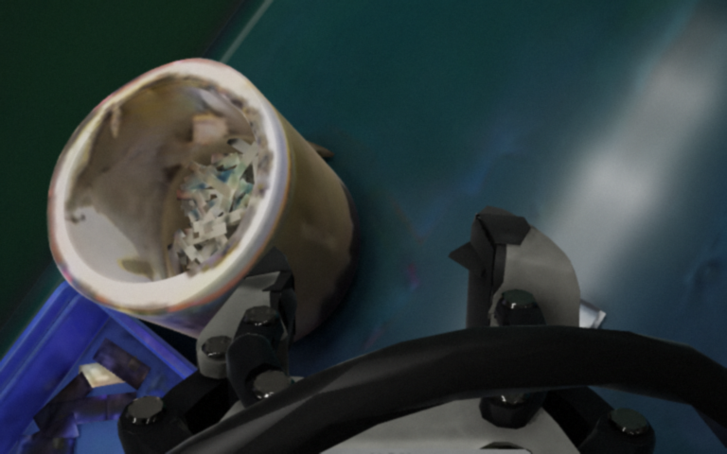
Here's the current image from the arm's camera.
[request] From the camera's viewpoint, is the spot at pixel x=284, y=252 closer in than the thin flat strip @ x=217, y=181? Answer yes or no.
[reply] yes
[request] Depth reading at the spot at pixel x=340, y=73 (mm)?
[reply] The estimated depth of the spot at pixel x=340, y=73 from the camera is 408 mm.
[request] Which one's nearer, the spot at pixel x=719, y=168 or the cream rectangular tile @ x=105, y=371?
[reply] Of the spot at pixel x=719, y=168 and the cream rectangular tile @ x=105, y=371, nearest the camera position is the spot at pixel x=719, y=168.
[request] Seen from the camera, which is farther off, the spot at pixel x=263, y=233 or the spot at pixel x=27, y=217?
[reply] As for the spot at pixel x=263, y=233 and the spot at pixel x=27, y=217, the farther away is the spot at pixel x=27, y=217.
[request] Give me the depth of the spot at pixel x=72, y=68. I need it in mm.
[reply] The distance between the camera and the spot at pixel x=72, y=68 comes out to 519 mm.
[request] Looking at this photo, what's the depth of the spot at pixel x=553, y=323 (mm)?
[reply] From the viewpoint of this photo, the spot at pixel x=553, y=323 is 175 mm away.
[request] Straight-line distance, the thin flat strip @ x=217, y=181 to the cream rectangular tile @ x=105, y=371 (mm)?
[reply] The thin flat strip @ x=217, y=181 and the cream rectangular tile @ x=105, y=371 are 111 mm apart.
